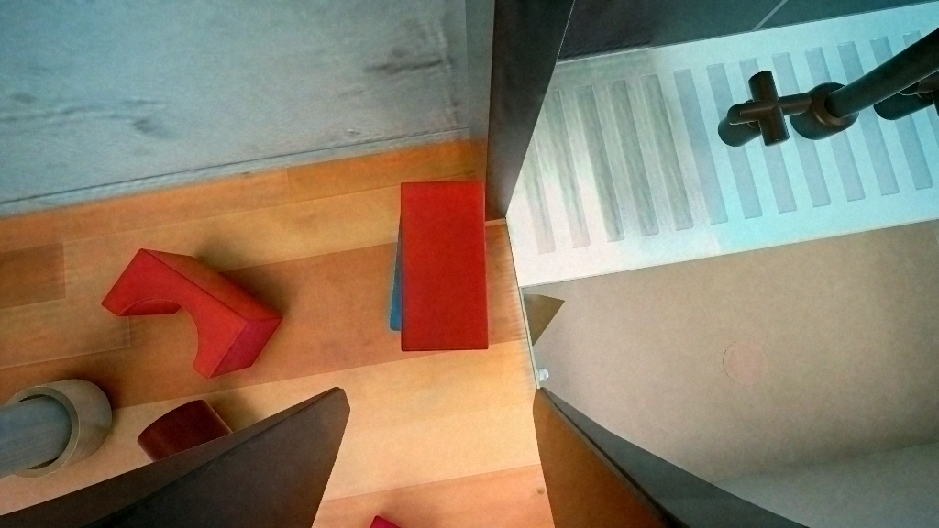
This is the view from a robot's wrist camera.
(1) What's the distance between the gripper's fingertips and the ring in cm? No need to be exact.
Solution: 18
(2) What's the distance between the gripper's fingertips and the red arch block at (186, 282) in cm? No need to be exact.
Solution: 13
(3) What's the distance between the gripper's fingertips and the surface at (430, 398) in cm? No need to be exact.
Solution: 7
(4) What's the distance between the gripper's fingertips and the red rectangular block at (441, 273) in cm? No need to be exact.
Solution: 4
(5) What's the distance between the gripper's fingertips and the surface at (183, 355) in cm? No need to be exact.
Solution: 15
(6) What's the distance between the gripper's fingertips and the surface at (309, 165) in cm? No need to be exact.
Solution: 15
